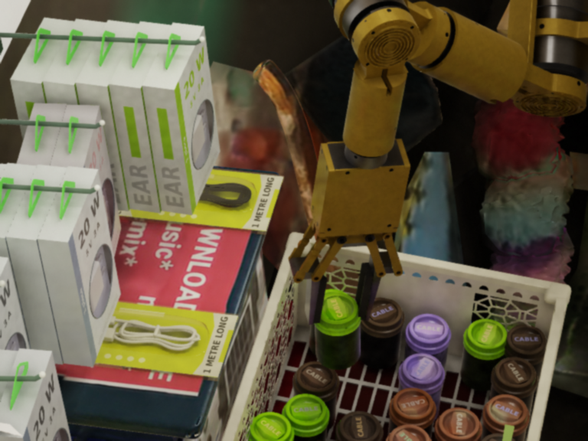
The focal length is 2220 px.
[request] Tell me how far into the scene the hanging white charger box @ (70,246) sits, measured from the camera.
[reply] 1.98 m
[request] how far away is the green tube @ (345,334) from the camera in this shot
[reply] 2.32 m
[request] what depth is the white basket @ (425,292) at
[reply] 2.48 m
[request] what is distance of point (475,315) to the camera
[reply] 3.66 m
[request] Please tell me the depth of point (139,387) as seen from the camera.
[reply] 2.21 m
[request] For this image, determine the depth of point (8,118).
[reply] 2.35 m
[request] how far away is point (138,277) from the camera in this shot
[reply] 2.32 m
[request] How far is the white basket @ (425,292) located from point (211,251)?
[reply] 0.28 m
